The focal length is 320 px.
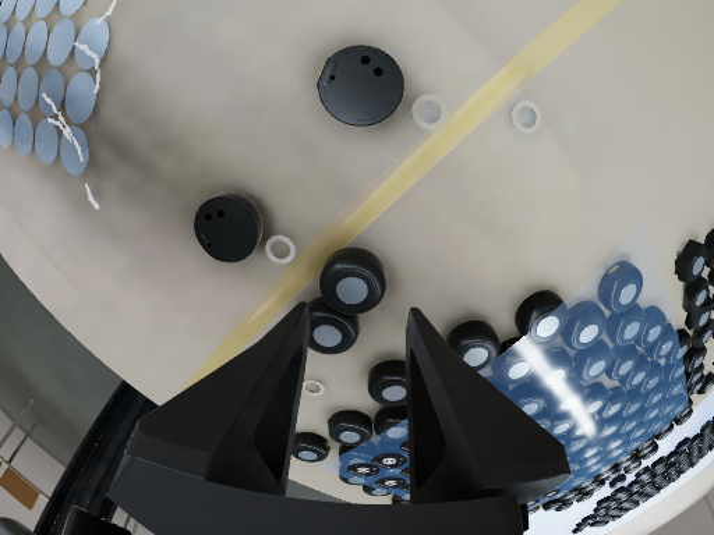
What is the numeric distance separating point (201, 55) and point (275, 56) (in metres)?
0.033

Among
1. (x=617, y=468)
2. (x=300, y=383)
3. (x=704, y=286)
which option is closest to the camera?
(x=300, y=383)

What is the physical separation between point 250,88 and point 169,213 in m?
0.071

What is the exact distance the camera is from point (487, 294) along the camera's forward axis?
149 mm

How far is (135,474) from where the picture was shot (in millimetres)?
37

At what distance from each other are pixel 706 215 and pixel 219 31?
290mm

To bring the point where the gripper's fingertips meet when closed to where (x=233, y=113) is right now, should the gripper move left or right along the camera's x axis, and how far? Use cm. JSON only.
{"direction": "left", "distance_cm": 5.1}

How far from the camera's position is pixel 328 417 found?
0.647 ft

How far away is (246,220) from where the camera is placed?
122mm

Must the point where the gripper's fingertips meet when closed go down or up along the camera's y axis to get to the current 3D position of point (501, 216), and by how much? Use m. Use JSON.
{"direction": "up", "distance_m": 0.041}

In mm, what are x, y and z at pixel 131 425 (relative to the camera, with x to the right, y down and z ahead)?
(-397, 279, 421)

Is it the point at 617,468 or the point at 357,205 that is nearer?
the point at 357,205

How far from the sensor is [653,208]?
12.1 centimetres

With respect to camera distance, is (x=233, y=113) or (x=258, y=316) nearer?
(x=233, y=113)

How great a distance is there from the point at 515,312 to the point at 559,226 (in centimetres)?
5.1

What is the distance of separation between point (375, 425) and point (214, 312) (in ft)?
0.387

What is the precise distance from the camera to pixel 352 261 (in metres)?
0.130

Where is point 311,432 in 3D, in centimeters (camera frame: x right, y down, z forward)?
(-3.2, 11.7, 20.6)

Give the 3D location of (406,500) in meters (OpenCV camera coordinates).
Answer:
(0.046, 0.215, 0.240)

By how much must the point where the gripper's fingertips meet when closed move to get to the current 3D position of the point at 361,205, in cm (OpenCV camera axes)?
(0.2, -4.4, 1.2)

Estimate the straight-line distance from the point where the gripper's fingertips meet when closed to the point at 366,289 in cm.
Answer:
1.8

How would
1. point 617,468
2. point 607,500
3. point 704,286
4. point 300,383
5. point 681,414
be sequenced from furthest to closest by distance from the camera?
point 607,500 → point 617,468 → point 681,414 → point 704,286 → point 300,383

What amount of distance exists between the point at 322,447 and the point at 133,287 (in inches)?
6.40

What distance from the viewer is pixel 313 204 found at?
0.132 metres

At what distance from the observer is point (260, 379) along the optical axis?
66 millimetres

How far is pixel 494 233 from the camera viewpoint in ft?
0.440
